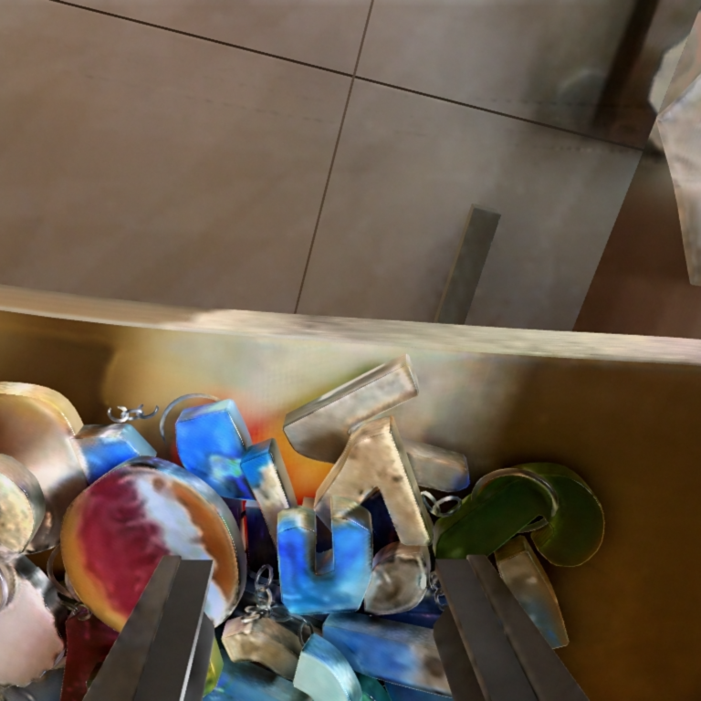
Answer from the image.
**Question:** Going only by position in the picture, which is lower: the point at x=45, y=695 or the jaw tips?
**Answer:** The point at x=45, y=695 is lower in the picture.

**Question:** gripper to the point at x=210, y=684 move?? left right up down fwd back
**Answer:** I'd say 30 millimetres left, 38 millimetres down and 21 millimetres forward.

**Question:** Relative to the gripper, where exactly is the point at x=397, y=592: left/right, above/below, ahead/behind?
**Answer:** Roughly 21 millimetres right, 14 millimetres down and 26 millimetres forward.

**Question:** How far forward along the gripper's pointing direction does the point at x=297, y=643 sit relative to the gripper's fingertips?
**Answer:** 31 millimetres more.

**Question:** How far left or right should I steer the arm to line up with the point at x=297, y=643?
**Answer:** Probably 6 millimetres left.

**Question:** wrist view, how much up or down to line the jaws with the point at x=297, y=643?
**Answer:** About 32 millimetres down.

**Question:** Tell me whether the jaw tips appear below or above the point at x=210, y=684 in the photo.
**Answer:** In the photo, the jaw tips are above the point at x=210, y=684.

